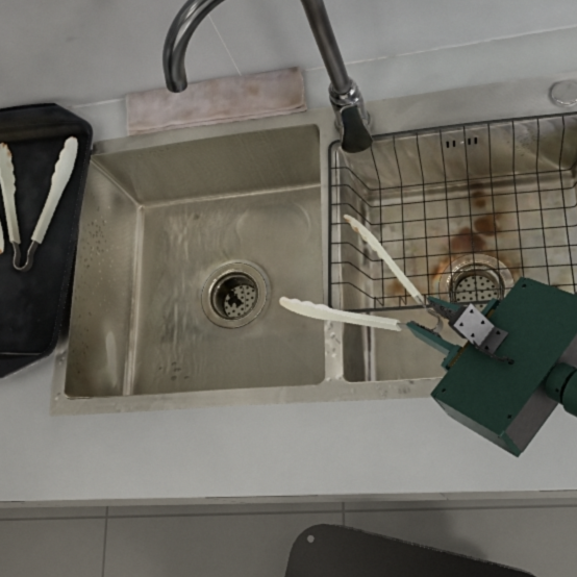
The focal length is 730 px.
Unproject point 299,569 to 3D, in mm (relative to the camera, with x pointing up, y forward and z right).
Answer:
(-503, 1302, 20)

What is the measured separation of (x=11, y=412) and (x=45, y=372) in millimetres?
71

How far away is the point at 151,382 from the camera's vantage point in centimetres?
116.8

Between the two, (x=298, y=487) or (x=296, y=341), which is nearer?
(x=298, y=487)

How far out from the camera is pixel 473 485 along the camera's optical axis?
0.833m

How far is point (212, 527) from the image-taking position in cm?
174.8

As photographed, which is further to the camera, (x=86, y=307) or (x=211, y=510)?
(x=211, y=510)

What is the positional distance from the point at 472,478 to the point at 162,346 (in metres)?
0.556

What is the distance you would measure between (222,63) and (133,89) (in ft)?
0.505

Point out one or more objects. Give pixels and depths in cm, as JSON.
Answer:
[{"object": "sink drain", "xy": [206, 303], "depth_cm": 119.1}, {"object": "strainer basket", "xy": [244, 285], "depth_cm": 123.4}, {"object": "pink cloth", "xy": [199, 96], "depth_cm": 109.1}]

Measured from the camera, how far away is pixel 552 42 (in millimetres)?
983

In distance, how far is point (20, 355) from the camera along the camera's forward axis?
3.314 ft

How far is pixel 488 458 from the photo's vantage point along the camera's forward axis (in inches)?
32.98

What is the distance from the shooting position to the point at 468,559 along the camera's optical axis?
1.237 m

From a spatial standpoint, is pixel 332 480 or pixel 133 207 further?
pixel 133 207

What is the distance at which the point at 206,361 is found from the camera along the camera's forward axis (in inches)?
45.51

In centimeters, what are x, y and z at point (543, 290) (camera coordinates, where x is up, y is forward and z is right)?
(-0.1, 68.4, 24.1)

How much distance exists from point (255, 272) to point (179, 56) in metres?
0.493
